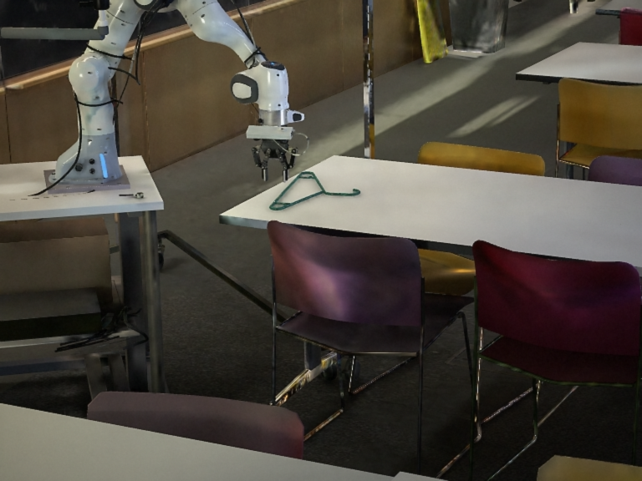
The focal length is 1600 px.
### which one is more distant the clothes rack at (369,83) or the purple chair at (347,301)
clothes rack

### From the camera, how far is the spot at pixel (272,124), in meters? Number only.
4.61

### Which one is farther, camera-wise: the spot at pixel (92,423) or the spot at pixel (456,162)?
spot at pixel (456,162)

